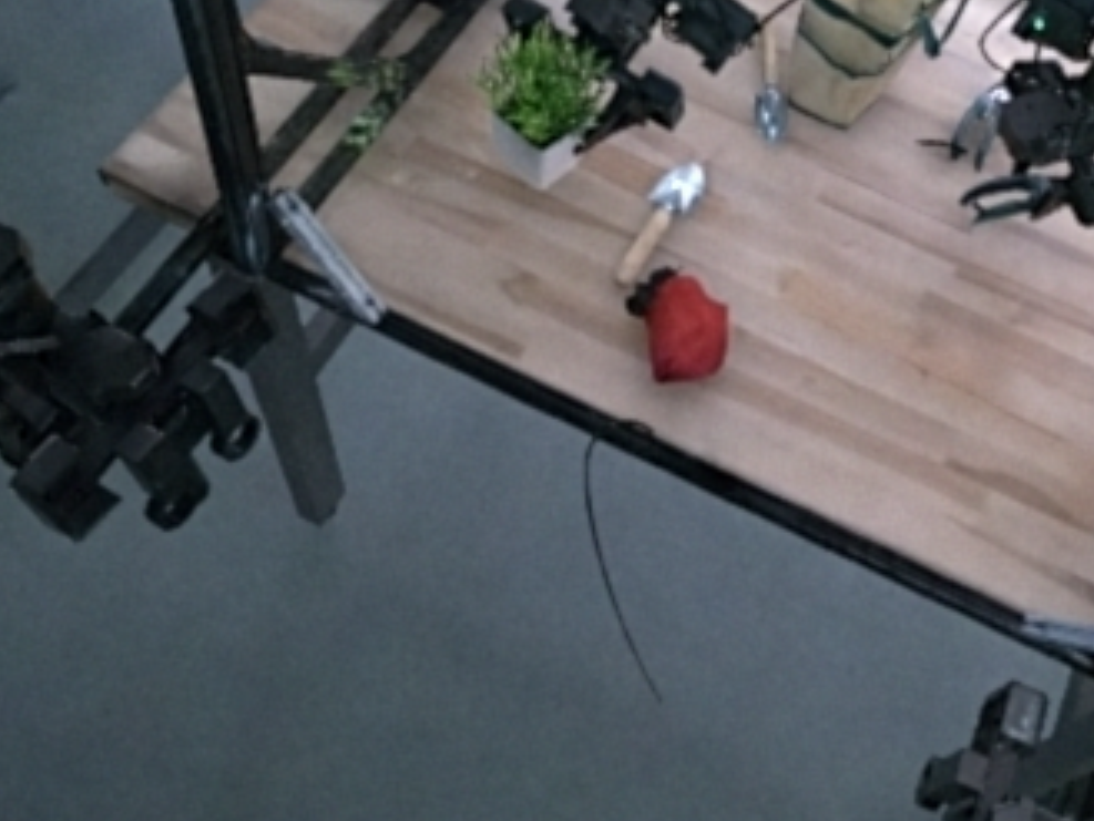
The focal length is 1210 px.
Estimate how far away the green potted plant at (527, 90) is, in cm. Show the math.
Real size ~ 9.9 cm
Endpoints: (489, 63), (584, 131)
Size in the image = sqrt((584 - 489)**2 + (131 - 63)**2) = 117 px
Distance = focal length * real size / size in the image = 1210 * 9.9 / 117 = 102.4 cm
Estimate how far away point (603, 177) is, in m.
1.192
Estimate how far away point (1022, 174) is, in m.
1.188
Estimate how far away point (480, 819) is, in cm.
172.5
